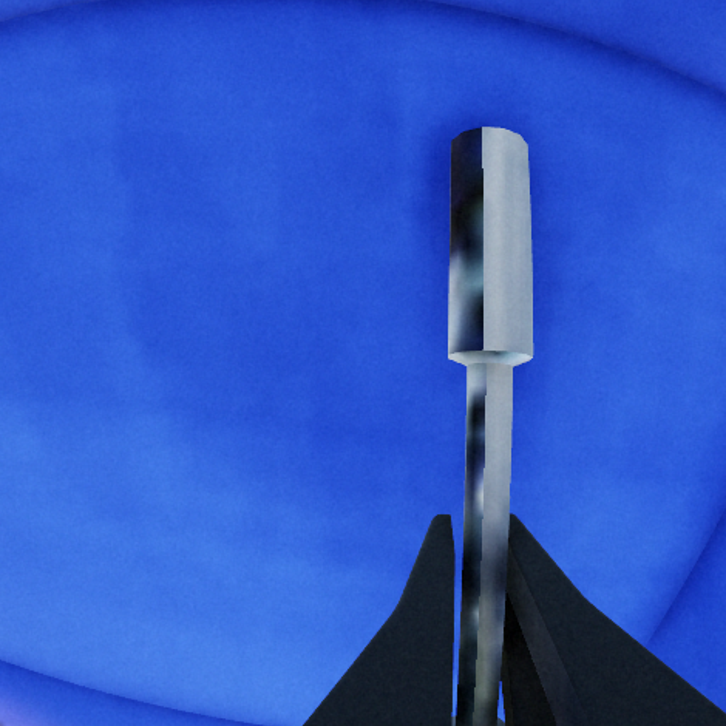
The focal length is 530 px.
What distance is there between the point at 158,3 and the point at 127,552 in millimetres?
167

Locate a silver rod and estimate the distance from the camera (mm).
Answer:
(479,294), 84 mm

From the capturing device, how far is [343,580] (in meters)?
0.163

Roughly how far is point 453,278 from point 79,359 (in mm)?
108

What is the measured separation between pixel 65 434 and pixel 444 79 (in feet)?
0.472

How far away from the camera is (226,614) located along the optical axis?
175mm

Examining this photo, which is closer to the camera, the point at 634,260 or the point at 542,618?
the point at 542,618

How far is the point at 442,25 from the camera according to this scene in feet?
0.329

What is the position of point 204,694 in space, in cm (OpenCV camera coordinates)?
(-7.8, 14.8, 20.2)

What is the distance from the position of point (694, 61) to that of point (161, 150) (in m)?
0.120

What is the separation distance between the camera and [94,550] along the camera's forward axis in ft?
0.550

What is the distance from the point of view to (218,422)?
14.2 centimetres

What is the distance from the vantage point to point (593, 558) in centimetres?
15.4

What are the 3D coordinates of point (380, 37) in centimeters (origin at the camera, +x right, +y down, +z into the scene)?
(0.2, -7.3, 10.2)

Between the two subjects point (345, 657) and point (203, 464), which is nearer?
point (203, 464)

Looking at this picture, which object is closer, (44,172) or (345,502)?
(44,172)

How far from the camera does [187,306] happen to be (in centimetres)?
12.9

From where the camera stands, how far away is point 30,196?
0.119 m
